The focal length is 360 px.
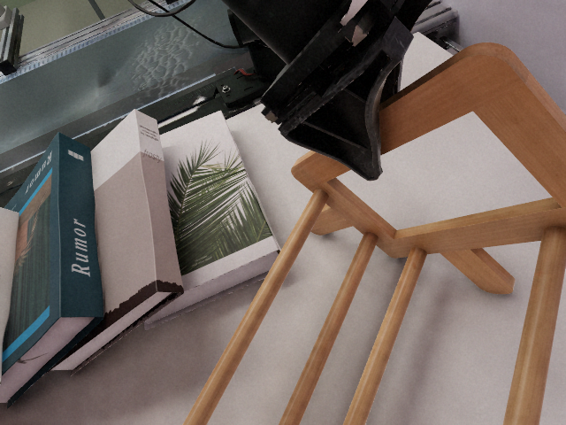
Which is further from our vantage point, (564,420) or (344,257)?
(344,257)

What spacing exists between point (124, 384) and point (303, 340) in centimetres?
19.2

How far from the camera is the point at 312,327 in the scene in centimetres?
36.3

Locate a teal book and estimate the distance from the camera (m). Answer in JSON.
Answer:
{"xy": [59, 313], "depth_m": 0.309}

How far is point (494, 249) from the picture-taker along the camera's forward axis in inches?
14.42

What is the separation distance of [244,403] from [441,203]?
0.971ft

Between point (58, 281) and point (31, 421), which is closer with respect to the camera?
point (58, 281)

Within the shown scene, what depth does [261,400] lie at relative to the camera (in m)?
0.335

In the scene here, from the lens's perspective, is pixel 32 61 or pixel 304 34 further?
pixel 32 61

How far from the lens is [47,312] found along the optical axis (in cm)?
32.5

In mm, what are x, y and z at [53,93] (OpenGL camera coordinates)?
(-485, 251, -762)

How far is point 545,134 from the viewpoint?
190 mm

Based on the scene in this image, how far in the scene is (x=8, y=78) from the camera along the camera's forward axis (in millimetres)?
858

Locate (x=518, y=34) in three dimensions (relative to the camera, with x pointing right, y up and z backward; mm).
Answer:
(343, 258, -524)

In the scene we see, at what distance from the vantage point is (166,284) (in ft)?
1.065

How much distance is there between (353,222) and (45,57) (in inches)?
36.41

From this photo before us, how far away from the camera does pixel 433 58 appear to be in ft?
1.819

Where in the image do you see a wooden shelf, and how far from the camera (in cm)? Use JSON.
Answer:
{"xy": [516, 104], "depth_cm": 18.4}

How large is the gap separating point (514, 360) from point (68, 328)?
398 mm
